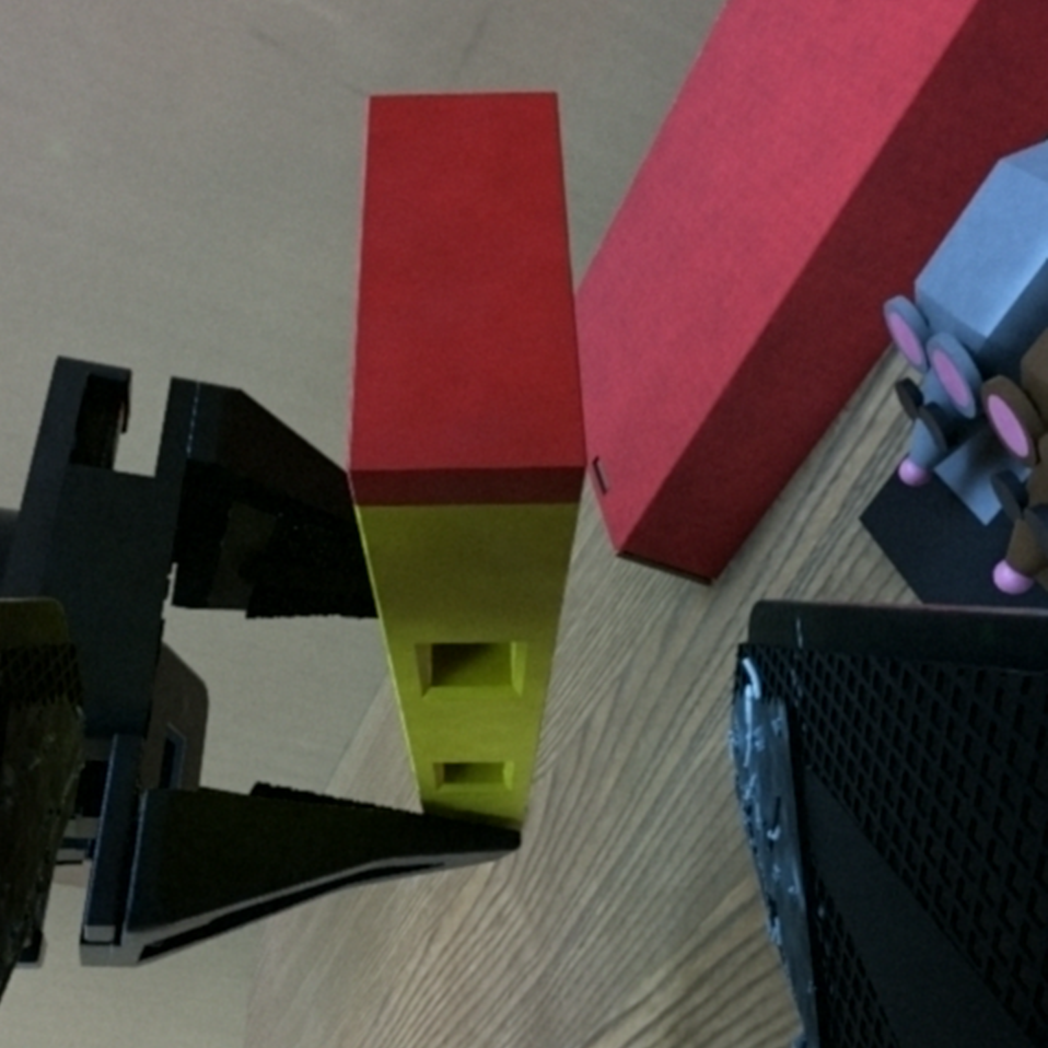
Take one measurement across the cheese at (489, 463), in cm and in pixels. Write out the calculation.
Physical size ≈ 2.0 cm
Opposite edges: (346, 463), (587, 463)
Size in the image = 587 - 346 = 241 px
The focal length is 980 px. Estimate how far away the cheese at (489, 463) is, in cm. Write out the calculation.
Distance = focal length × physical size / size in the image = 980 × 2.0 / 241 = 8.1 cm
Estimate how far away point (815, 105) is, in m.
0.316
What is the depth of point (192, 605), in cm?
23.3
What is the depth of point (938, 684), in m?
0.049
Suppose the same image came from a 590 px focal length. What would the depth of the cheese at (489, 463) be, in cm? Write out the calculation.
Distance = focal length × physical size / size in the image = 590 × 2.0 / 241 = 4.9 cm
